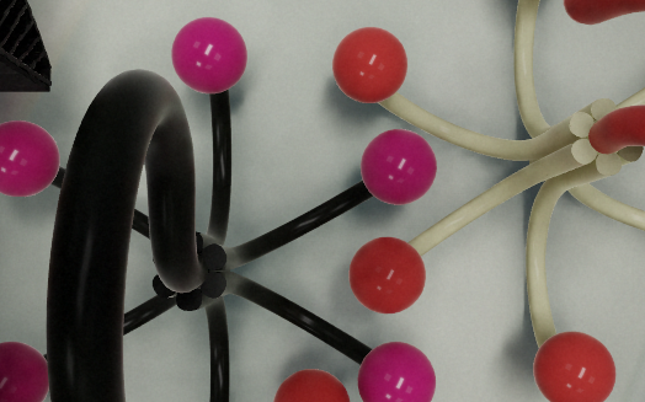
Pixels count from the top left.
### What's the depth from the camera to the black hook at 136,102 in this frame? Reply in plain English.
In camera coordinates, the black hook at 136,102 has a depth of 3.8 inches.

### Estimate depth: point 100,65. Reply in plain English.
The z-distance from the camera to point 100,65 is 8.9 inches.

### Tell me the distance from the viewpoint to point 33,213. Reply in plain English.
The distance from the camera to point 33,213 is 8.7 inches.

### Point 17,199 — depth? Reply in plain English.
From where the picture was taken, point 17,199 is about 8.8 inches away.

